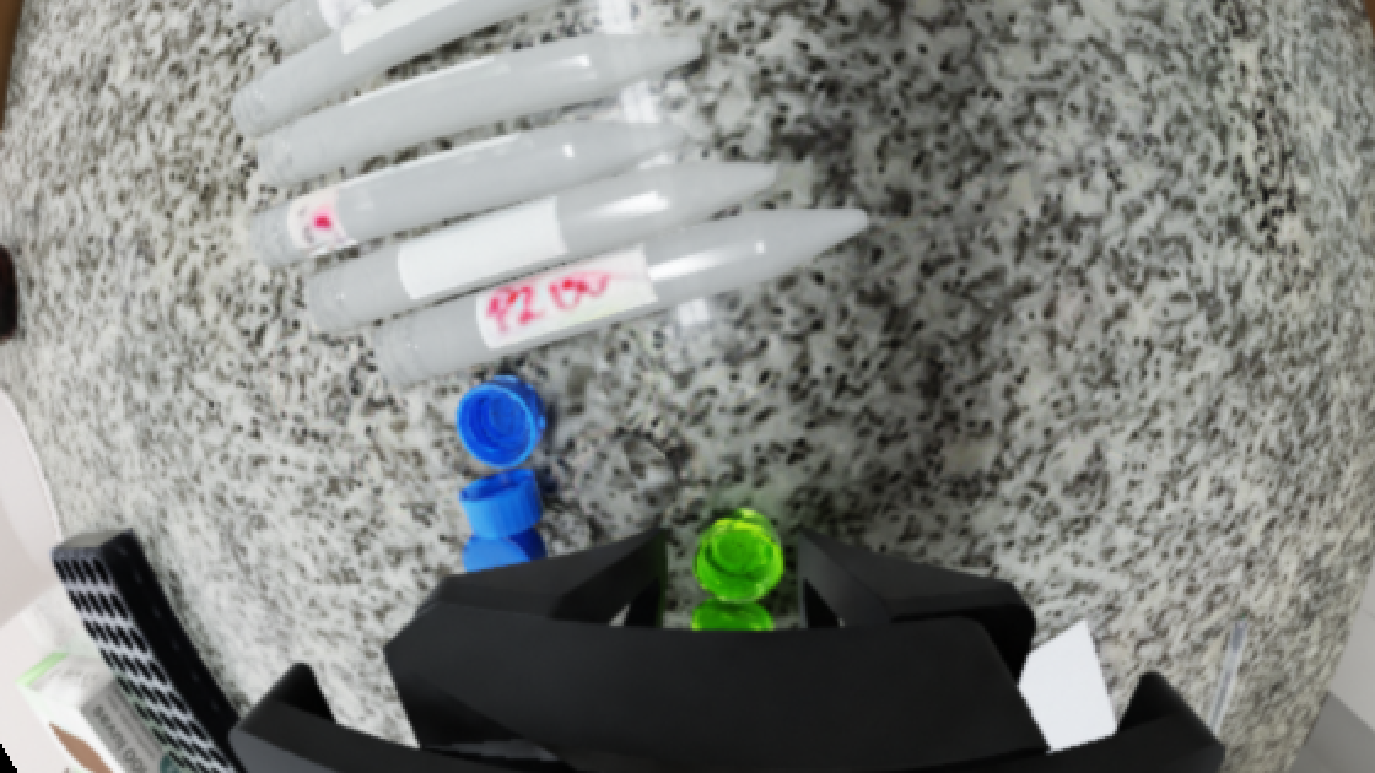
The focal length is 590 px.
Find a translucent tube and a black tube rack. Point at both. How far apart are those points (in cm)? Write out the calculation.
Translucent tube: pixel (516, 229), depth ≈ 11.7 cm
Black tube rack: pixel (123, 563), depth ≈ 13.7 cm
Difference in the image plane ≈ 25.3 cm
Depth difference = 13.7 - 11.7 = 2.0 cm
Distance = √(difference in the image plane² + depth difference²) = √(25.3² + 2.0²) = 25.4 cm
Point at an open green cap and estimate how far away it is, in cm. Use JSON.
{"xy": [732, 541], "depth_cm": 14.4}
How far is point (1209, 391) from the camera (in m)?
0.141
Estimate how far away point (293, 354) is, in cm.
13.7
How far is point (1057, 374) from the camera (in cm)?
14.0
